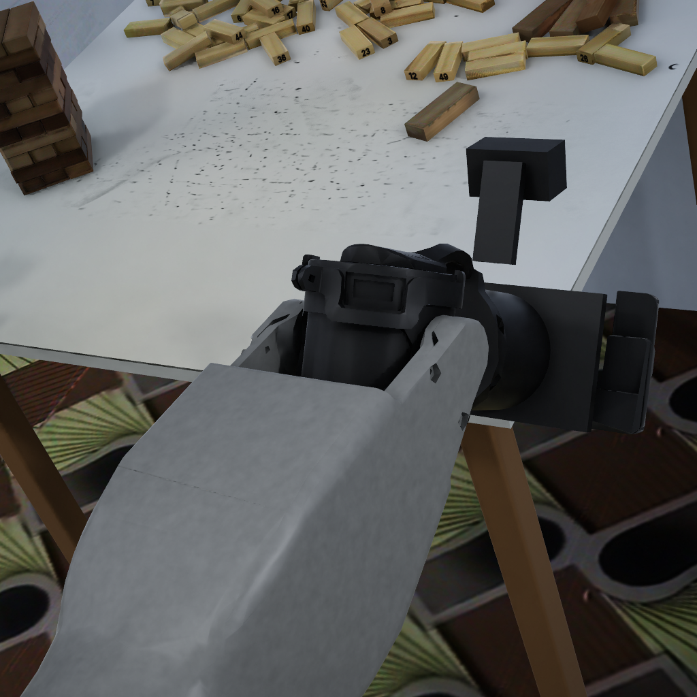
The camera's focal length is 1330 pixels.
hey which is further back, the light block at <251, 43> or the brown block at <441, 113>
the light block
camera to the tower block at <45, 108> distance pls
Don't use digits.
one thousand one hundred sixty-six millimetres
Estimate the camera's range to pixel <112, 439>. Don't use digits.
one thousand seven hundred sixty-two millimetres
How far is it from pixel <576, 174> over to the tower block at <45, 108>? Don't use digits.
four hundred seventy-four millimetres
